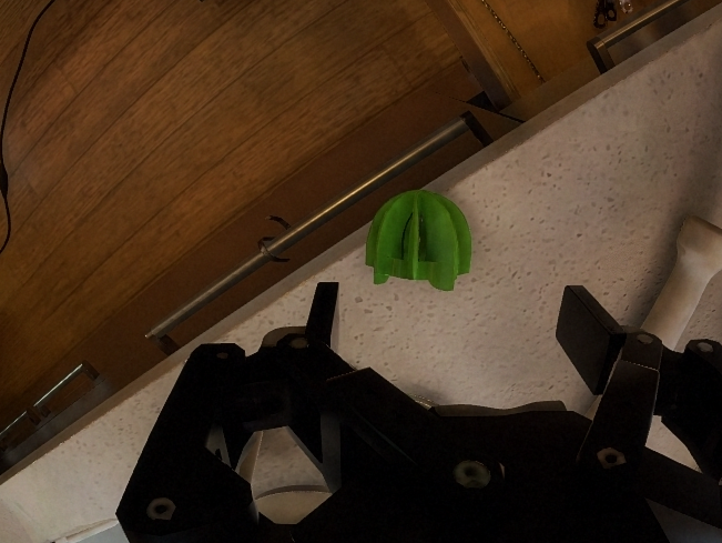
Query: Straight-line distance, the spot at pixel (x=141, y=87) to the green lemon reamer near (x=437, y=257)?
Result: 114.7cm
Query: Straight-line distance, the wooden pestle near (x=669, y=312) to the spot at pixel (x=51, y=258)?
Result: 155.6cm
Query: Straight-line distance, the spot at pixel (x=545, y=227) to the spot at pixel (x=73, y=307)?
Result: 150.2cm
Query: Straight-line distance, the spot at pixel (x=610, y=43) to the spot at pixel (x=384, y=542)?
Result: 36.7cm
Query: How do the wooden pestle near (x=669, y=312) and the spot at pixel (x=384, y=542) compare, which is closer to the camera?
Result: The spot at pixel (x=384, y=542)
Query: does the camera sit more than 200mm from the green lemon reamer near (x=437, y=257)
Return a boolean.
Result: True
